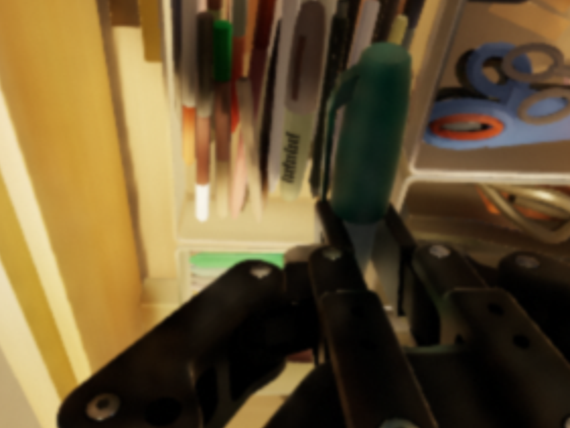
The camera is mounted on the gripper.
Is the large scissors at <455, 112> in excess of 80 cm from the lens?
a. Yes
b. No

b. No

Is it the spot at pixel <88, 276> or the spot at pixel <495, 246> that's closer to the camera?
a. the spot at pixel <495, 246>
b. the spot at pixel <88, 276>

b. the spot at pixel <88, 276>

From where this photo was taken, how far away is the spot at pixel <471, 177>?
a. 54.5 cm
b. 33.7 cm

b. 33.7 cm

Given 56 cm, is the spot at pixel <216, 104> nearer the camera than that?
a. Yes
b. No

a. Yes

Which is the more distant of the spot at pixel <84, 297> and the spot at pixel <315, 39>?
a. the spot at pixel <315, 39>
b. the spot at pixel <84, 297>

b. the spot at pixel <84, 297>

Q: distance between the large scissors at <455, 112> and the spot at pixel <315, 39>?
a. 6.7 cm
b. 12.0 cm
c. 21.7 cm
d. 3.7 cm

b. 12.0 cm

